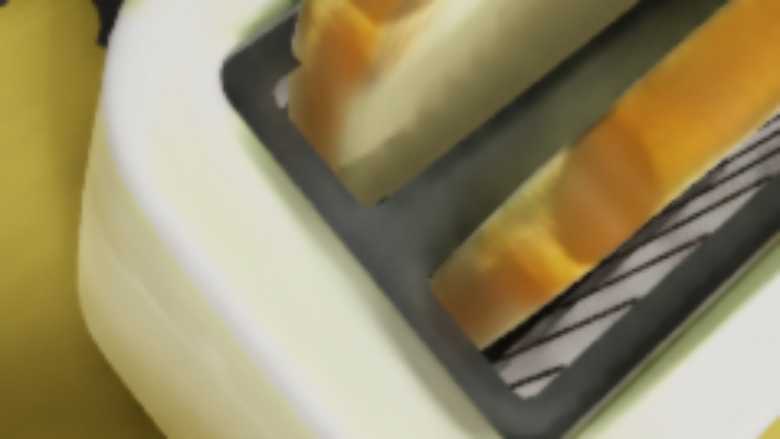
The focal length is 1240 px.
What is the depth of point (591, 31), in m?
0.290
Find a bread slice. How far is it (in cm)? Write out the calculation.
Location: (660, 109)
Endpoints: (701, 26), (776, 113)
Apparent span = sqrt((776 - 701)^2 + (113 - 26)^2) = 115 px
Physical span: about 1.6 cm
Depth = focal length * physical span / apparent span = 1240 * 1.6 / 115 = 17.3 cm
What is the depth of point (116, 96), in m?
0.196
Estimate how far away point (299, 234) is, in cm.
19.6
